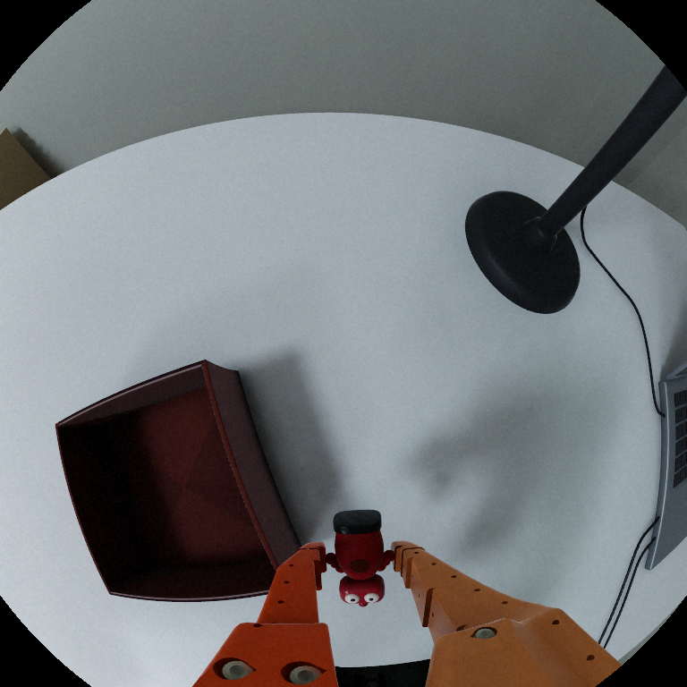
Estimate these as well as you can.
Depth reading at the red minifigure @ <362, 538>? 8.3 centimeters.
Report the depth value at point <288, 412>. 16.9 centimeters.
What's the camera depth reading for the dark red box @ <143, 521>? 14.3 centimeters.
